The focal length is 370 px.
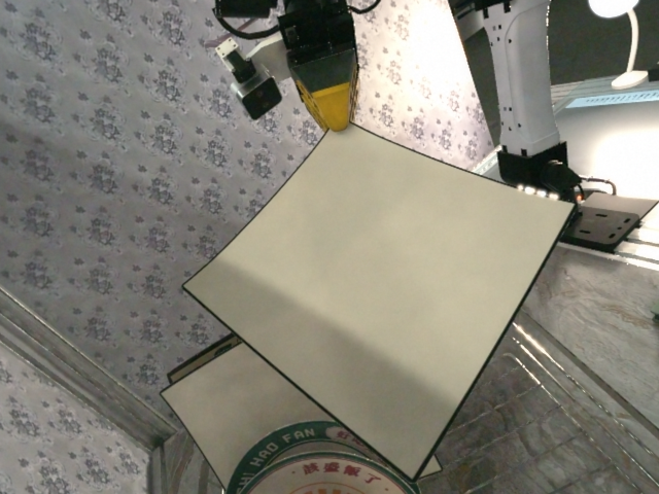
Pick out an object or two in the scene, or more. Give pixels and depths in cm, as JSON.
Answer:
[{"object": "large cream board", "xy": [373, 223], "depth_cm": 31.1}]

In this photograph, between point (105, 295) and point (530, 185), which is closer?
point (530, 185)

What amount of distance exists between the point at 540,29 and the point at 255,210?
0.51 m

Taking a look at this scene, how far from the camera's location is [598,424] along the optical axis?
1.085ft

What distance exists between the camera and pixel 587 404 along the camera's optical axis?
397 mm

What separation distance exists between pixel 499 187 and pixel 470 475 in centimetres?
30.6

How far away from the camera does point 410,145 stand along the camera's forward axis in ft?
2.76

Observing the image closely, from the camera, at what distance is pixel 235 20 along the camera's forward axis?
62.4 cm

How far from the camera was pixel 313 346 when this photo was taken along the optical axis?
0.865ft

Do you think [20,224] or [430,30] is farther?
[430,30]

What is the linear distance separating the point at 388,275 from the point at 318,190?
10.1cm

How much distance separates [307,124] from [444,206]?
49.0 cm

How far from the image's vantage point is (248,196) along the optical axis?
2.311ft

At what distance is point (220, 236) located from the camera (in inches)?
27.49

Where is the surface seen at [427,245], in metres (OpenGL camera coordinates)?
(0.076, 0.001, -0.290)

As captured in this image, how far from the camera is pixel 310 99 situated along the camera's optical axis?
35.4cm

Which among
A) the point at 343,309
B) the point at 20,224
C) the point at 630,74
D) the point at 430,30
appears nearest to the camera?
the point at 343,309

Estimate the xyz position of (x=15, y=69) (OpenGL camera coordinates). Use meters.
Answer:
(-0.444, 0.251, -0.513)
